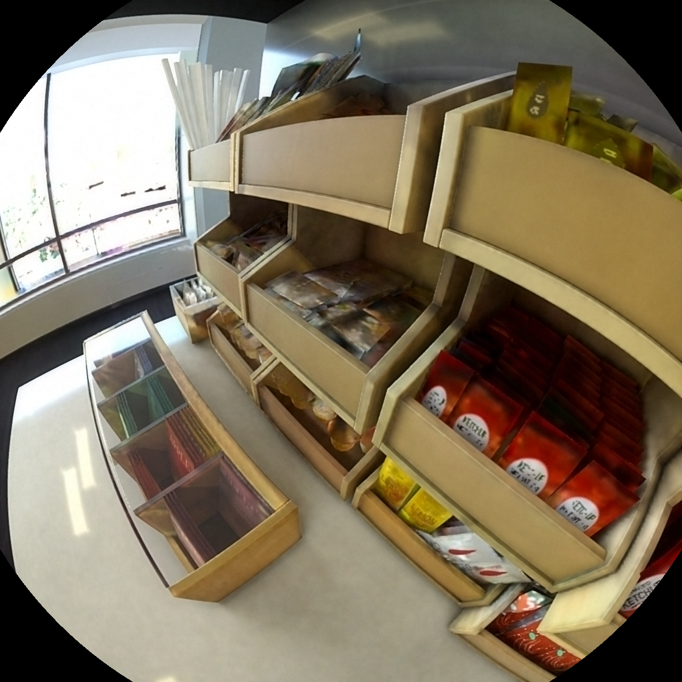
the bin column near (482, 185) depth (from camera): 7 cm.
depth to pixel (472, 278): 14 cm.
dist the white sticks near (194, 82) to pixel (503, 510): 47 cm.
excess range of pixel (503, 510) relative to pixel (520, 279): 3 cm.
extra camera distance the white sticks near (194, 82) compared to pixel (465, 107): 12 cm.
